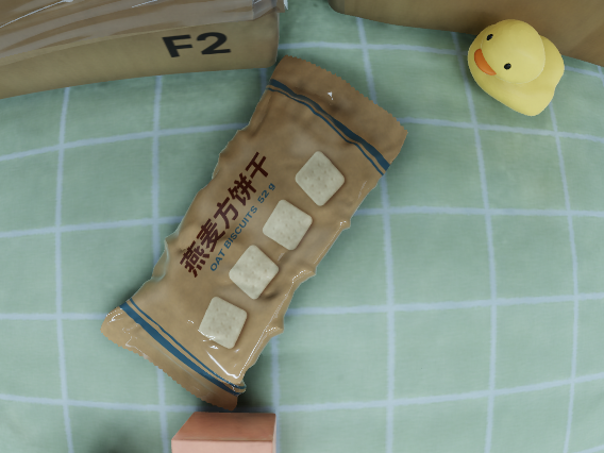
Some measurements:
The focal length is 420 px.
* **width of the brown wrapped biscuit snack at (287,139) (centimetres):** 5.2
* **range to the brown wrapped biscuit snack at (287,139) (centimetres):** 15.1
